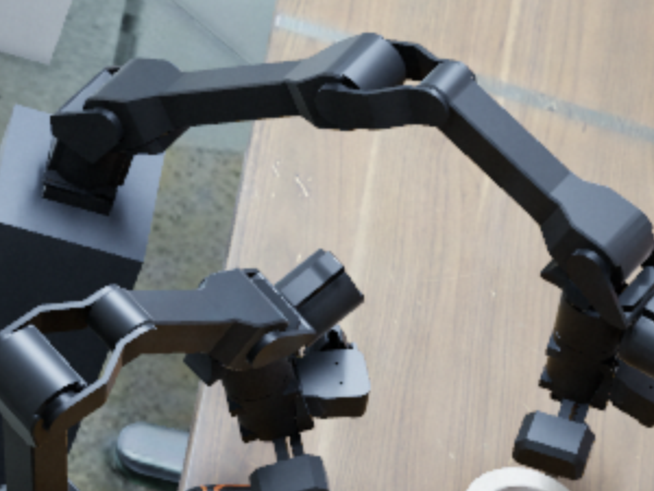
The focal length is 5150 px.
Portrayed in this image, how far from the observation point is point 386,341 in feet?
14.815

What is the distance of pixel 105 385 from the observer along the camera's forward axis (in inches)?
152.78

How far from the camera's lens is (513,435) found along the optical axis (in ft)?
14.720

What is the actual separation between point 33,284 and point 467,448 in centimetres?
41.3

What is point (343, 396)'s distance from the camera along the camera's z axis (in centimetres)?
418.3

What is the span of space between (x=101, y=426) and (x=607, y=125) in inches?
37.18

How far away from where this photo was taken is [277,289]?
13.597 feet

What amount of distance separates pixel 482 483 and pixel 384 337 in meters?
0.184

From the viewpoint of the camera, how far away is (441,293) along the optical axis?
4.569 metres

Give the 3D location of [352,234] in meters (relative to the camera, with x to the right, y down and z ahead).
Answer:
(0.022, -0.010, 4.584)

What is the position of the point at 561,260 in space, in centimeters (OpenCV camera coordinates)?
(19.2, 1.2, 420.4)

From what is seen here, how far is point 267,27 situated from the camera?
5841 millimetres

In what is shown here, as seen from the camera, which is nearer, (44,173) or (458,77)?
(458,77)

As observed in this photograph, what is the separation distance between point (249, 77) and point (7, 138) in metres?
0.311

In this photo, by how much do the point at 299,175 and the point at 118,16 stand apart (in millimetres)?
1308

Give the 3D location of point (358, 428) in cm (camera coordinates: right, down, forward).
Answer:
(2.7, 15.8, 444.3)

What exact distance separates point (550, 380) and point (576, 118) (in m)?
0.506

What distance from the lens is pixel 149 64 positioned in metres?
4.435

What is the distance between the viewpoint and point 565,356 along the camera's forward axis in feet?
14.014
